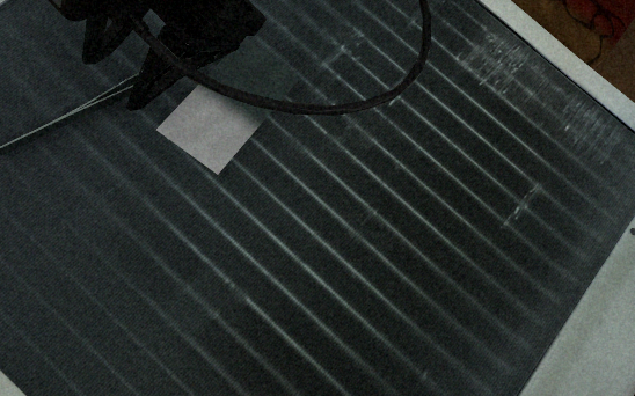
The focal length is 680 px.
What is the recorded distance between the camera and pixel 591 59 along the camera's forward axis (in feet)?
2.862

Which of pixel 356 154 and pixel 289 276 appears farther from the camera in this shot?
pixel 356 154

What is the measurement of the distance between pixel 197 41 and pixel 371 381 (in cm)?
24.3

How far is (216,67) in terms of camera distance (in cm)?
50.1

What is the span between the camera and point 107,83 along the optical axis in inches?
18.93

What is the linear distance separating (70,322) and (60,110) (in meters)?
0.149

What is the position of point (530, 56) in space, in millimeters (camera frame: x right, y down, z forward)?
(180, -120, 575)

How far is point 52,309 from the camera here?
16.40 inches

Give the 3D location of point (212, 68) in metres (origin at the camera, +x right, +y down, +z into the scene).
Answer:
(-0.078, -0.097, 0.504)

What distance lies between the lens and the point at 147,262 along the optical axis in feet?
1.444

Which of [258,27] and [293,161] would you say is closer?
[258,27]

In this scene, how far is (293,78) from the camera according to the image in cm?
51.2

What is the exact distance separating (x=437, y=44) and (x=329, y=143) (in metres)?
0.136

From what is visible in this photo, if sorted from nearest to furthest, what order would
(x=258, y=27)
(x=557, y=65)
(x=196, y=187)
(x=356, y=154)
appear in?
(x=258, y=27) → (x=196, y=187) → (x=356, y=154) → (x=557, y=65)

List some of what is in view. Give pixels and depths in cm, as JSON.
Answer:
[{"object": "long thin strips", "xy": [116, 96], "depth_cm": 47.3}]

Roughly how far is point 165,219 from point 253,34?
136 mm

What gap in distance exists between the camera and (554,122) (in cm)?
55.5

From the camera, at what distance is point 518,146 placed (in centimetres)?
53.8
